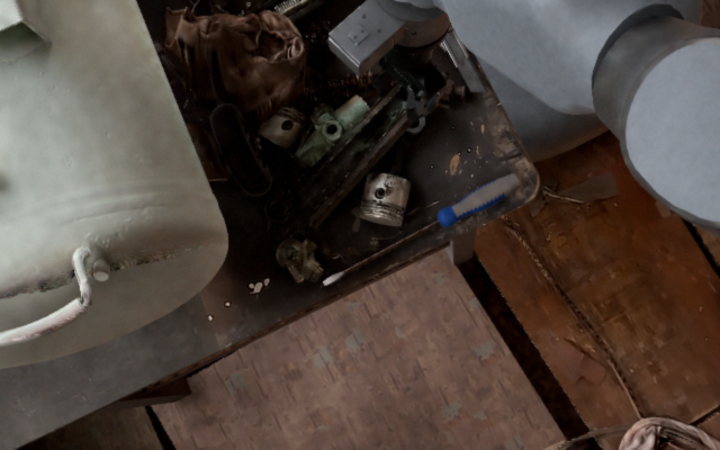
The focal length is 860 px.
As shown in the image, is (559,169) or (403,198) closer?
(403,198)

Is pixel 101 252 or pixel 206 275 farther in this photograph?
pixel 206 275

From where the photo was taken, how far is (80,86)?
0.709 m

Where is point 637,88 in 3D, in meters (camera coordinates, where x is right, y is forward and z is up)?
(0.138, 0.425, 0.068)

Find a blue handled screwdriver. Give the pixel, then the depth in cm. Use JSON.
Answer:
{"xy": [511, 181], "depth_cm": 96.9}

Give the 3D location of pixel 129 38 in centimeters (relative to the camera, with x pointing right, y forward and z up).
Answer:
(-21.0, 78.0, 17.0)

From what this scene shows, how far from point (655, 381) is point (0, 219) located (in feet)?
4.370

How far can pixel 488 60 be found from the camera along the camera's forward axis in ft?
1.960

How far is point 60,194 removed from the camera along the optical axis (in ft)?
2.188

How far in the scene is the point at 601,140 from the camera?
1.727m

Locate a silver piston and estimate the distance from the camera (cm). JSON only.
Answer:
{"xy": [395, 190], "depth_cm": 95.8}

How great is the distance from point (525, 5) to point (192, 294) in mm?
465

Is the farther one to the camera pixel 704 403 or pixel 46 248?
pixel 704 403

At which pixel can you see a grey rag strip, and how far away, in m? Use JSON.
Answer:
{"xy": [646, 432], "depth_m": 1.595}

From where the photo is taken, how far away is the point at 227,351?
146.9 centimetres

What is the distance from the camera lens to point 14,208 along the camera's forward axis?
0.658 metres

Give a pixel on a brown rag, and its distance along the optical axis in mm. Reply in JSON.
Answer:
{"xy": [257, 48], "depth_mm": 959}

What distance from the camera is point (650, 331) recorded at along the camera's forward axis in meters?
1.657

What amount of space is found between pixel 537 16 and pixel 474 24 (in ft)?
0.284

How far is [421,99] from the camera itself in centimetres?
84.6

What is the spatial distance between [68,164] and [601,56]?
16.50 inches
